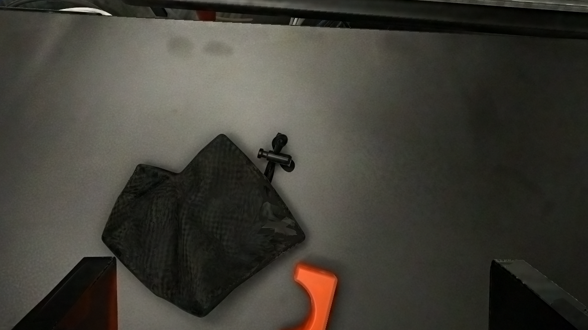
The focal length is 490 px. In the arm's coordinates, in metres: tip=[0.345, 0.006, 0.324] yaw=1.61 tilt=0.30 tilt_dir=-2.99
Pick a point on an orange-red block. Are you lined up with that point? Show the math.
Orange-red block: pixel (321, 283)
Where the gripper would land: (290, 231)
Offset right in the image ~ 0.021 m
Offset up in the image ~ -0.034 m
Image right, in the arm's axes = (cos(yaw), sin(yaw)) = (cos(1.61), sin(1.61)) = (-0.039, 0.999)
Image up, in the arm's axes = (-sin(yaw), cos(yaw)) = (-0.999, -0.039)
Move = offset right * image right + offset up * image up = 0.021 * (-0.039, 0.999) + (-0.034) * (-0.999, -0.039) = (0.033, 0.022) m
New position = tip + move = (0.345, 0.006) + (0.033, 0.022) = (0.378, 0.028) m
Distance to move = sqrt(0.033**2 + 0.022**2) = 0.040 m
Lined up (within 0.02 m)? 0.040 >= 0.02, so no
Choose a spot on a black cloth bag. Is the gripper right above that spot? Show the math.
Black cloth bag: pixel (202, 229)
Where the gripper would land: (290, 231)
Offset right in the image ~ -0.065 m
Offset up in the image ~ 0.003 m
Image right, in the arm's axes = (cos(yaw), sin(yaw)) = (cos(1.61), sin(1.61)) = (-0.039, 0.999)
Image up, in the arm's axes = (-sin(yaw), cos(yaw)) = (-0.999, -0.039)
Move = offset right * image right + offset up * image up = -0.065 * (-0.039, 0.999) + 0.003 * (-0.999, -0.039) = (0.000, -0.065) m
New position = tip + move = (0.345, 0.006) + (0.000, -0.065) = (0.345, -0.059) m
Distance to move = sqrt(0.000**2 + (-0.065)**2) = 0.065 m
Lined up (within 0.02 m)? 0.065 >= 0.02, so no
